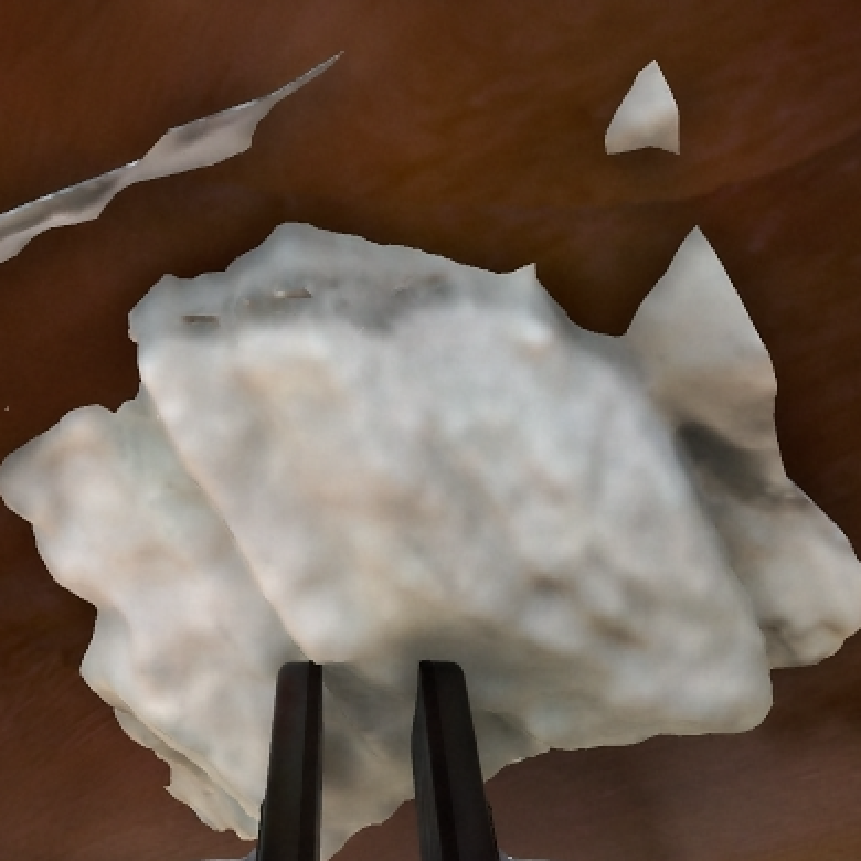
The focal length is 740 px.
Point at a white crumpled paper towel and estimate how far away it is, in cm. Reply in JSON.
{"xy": [442, 400], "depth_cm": 9.3}
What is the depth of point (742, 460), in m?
0.109
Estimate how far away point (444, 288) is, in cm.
10.1
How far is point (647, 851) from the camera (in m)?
0.185
